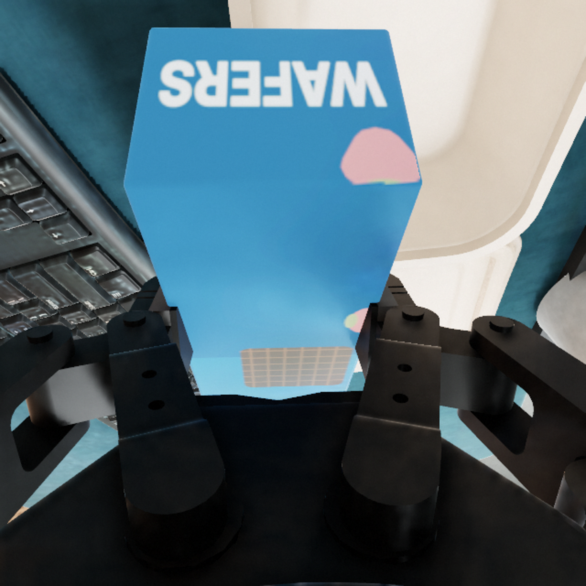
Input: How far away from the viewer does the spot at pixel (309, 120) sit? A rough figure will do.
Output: 10 cm
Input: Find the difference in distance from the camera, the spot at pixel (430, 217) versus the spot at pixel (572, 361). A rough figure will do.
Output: 16 cm
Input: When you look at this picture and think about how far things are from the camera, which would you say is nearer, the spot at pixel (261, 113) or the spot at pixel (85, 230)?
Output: the spot at pixel (261, 113)
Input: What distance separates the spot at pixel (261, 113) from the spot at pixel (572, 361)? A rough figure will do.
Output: 8 cm
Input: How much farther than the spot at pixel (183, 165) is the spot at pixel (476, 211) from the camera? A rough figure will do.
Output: 17 cm
